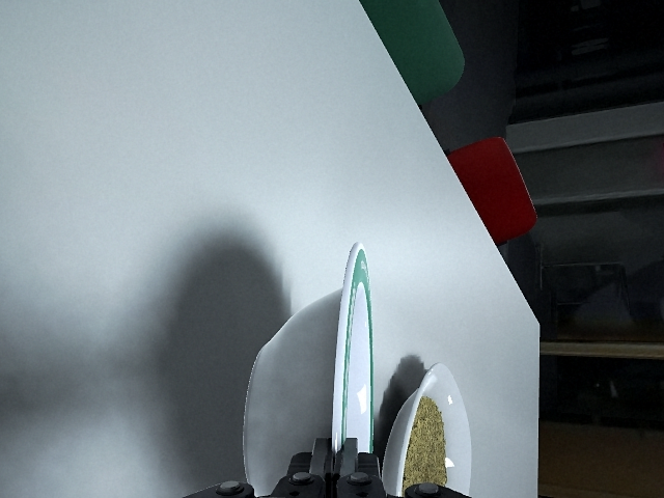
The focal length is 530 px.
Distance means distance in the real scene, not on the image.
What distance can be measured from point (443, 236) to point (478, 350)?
0.238 metres

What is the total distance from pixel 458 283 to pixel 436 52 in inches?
12.64

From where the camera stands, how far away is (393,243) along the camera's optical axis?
562 mm

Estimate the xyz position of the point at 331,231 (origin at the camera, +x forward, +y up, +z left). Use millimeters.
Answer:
(447, 14, 0)

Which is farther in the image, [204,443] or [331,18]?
[331,18]

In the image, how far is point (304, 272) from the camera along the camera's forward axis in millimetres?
408

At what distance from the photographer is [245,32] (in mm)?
359

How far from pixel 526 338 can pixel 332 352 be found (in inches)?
44.30

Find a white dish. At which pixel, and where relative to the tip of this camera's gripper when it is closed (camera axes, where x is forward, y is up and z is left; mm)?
[453,425], offset (432, -131, -142)

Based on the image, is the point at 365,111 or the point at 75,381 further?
the point at 365,111

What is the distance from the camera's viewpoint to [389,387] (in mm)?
535

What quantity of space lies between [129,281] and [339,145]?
0.821 feet

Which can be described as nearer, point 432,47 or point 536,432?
point 432,47

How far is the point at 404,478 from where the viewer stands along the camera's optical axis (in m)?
0.504

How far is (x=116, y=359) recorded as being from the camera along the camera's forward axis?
26.0cm

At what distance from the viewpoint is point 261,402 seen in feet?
0.712

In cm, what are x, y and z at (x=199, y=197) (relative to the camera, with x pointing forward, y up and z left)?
(31.4, 3.0, 7.7)

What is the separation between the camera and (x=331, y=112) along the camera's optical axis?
0.457 meters
